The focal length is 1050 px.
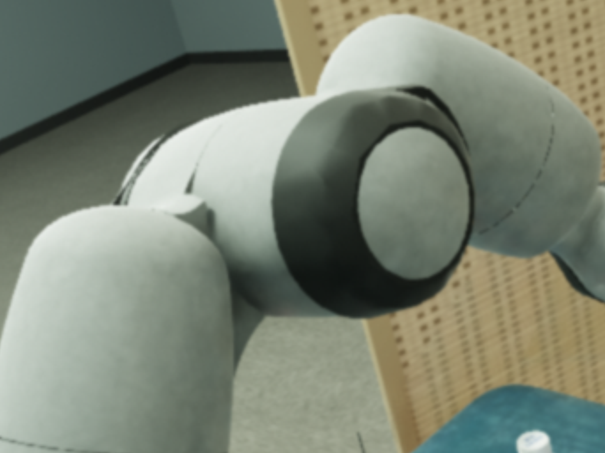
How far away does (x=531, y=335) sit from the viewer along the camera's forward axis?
4.856ft

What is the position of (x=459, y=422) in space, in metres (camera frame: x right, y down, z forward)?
(0.199, 0.248, 1.314)

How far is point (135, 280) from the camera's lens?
1.471ft

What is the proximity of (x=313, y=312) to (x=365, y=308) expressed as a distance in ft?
0.124

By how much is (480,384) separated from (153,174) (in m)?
0.999

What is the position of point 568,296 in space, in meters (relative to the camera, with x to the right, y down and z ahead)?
(0.383, 0.100, 1.494)

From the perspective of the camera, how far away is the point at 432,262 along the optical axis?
46.7cm

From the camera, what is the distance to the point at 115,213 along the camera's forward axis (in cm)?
47.1

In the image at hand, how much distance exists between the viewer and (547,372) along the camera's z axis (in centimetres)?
150.9

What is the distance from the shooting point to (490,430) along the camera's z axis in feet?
4.195

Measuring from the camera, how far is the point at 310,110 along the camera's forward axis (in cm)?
47.7

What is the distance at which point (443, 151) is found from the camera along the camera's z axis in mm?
471

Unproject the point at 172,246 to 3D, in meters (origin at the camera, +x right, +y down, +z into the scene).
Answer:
(-0.056, 0.009, 0.461)

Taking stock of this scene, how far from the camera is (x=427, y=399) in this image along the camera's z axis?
4.671 feet

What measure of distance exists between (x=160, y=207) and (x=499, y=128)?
0.616ft
